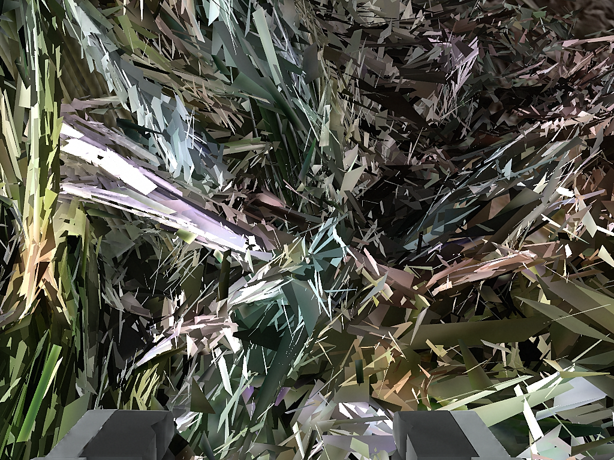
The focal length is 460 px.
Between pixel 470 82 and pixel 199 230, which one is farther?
pixel 470 82

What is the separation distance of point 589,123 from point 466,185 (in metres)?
0.134

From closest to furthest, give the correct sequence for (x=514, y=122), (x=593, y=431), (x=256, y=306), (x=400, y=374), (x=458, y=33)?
(x=593, y=431) < (x=400, y=374) < (x=256, y=306) < (x=514, y=122) < (x=458, y=33)

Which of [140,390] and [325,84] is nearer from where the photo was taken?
[140,390]

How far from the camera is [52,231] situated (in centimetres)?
30.9

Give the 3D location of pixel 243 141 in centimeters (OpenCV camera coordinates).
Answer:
(-6.5, -9.1, 47.1)

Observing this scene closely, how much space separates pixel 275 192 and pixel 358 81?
0.168 meters

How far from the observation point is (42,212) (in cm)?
31.3

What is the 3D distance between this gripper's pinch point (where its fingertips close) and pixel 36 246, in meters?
0.272

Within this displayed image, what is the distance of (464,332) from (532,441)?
0.358 feet

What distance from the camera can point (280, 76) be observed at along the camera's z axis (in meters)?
0.421

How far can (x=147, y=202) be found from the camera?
0.400 metres

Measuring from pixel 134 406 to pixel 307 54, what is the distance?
36.7 cm

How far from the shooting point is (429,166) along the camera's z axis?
1.946 ft

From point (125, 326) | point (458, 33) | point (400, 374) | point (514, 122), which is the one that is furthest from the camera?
point (458, 33)

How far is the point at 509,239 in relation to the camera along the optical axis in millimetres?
452

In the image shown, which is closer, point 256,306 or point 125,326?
point 125,326

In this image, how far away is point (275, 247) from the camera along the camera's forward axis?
473 mm

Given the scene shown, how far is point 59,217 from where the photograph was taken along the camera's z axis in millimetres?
368

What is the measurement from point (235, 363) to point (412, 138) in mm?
369

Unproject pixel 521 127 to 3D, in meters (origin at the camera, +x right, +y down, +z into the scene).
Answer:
(0.250, -0.119, 0.535)

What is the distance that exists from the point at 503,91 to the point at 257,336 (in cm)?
49.8

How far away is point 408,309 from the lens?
485mm

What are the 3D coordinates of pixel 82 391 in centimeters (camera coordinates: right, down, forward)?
(-21.0, 15.1, 43.0)

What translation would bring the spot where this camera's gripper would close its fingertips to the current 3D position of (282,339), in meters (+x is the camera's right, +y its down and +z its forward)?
(-0.017, 0.054, 0.308)

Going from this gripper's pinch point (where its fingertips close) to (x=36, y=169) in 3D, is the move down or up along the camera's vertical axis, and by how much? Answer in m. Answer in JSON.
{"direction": "up", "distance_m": 0.081}

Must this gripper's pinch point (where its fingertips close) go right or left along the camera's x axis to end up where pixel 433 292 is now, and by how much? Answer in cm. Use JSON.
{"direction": "right", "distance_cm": 12.1}
